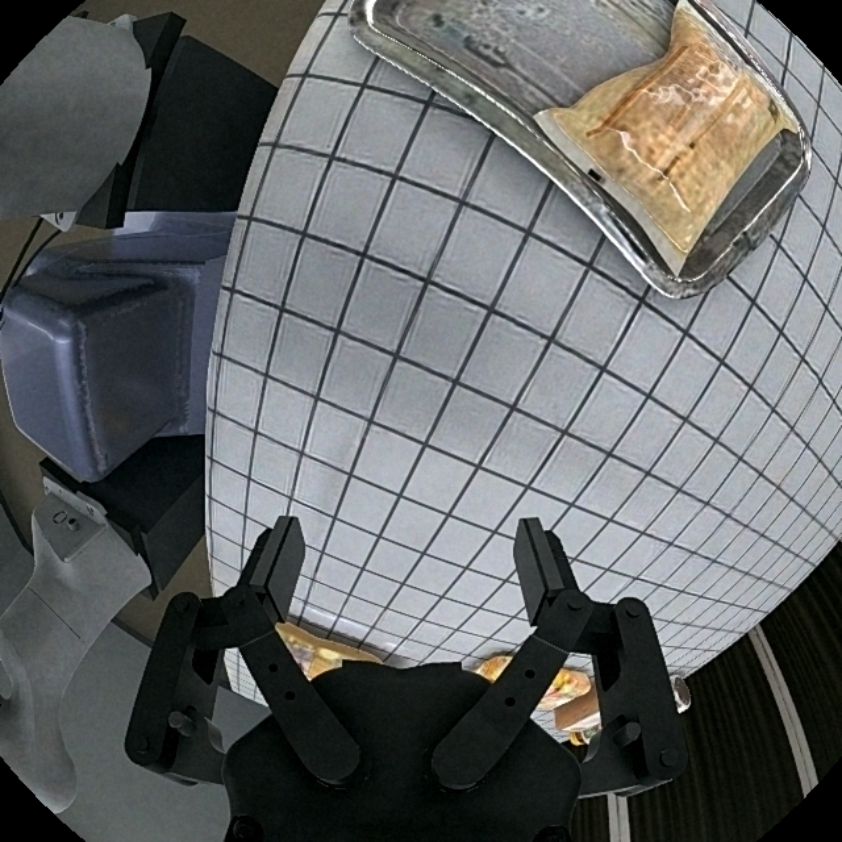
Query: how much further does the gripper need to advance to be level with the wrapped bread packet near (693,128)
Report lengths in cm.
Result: 4.2 cm.
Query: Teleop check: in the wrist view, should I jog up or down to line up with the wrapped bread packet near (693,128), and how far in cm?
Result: Up 18.0 cm.
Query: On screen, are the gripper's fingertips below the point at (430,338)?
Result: Yes.
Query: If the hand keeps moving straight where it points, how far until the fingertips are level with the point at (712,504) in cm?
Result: 6.8 cm.
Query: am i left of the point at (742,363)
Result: Yes.
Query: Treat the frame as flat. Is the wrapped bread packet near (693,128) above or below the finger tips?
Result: Above.
